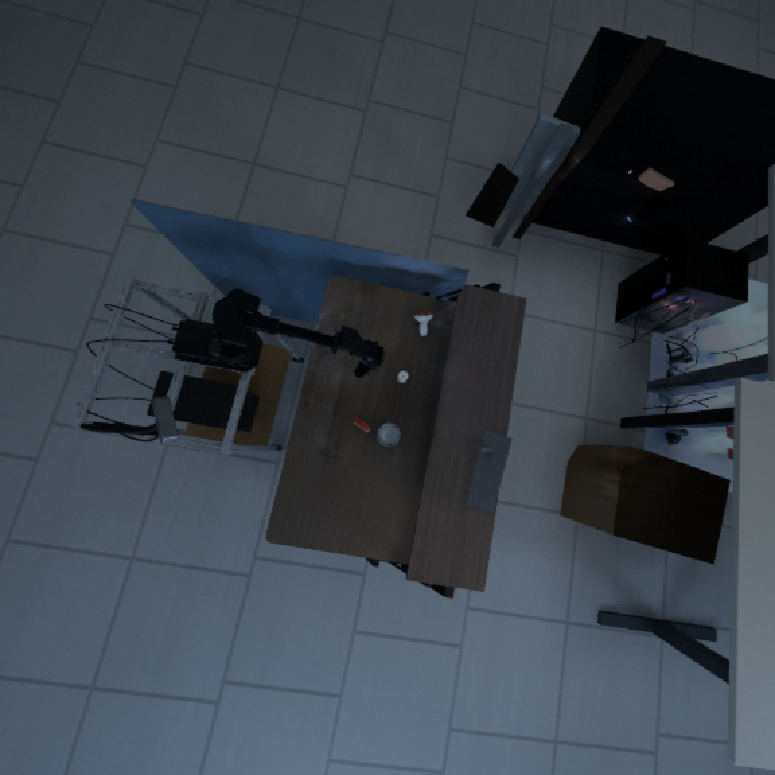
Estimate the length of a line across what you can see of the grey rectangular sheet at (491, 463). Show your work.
True size ≈ 19.9 cm
Endpoints: (479, 508), (499, 434)
Size in the image = √((499 - 479)² + (508 - 434)²) = 77 px
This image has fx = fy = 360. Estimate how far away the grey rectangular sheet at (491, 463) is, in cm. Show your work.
Depth = focal length × true size / size in the image = 360 × 19.9 / 77 = 93.0 cm
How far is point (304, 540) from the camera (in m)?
0.98
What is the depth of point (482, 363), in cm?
99.6
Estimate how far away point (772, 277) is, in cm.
132.4
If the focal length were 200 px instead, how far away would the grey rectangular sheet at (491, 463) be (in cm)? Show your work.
Depth = focal length × true size / size in the image = 200 × 19.9 / 77 = 51.7 cm
